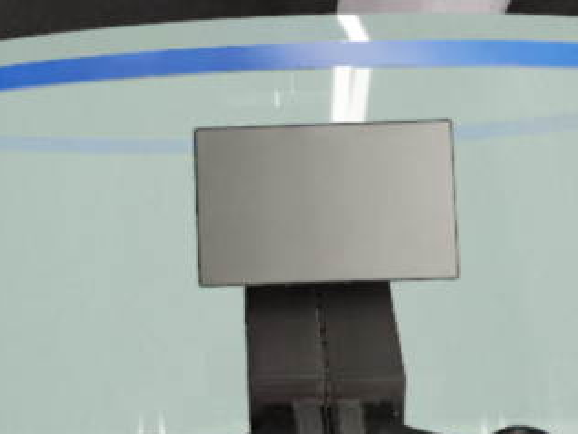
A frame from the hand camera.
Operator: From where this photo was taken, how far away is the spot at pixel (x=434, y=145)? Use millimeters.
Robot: It's 155 millimeters away.
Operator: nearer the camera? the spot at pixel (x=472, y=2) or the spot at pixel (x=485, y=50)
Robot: The spot at pixel (x=485, y=50), by the look of it.
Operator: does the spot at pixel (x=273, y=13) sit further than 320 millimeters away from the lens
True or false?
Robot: true
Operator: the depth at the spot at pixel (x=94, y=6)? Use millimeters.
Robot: It's 479 millimeters away.
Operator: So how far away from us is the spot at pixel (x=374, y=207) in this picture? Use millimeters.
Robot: 155 millimeters, roughly.
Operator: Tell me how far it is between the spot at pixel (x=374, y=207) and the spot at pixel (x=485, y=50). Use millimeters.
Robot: ~43 millimeters
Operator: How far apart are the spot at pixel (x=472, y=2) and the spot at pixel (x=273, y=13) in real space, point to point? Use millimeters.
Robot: That's roughly 62 millimeters.
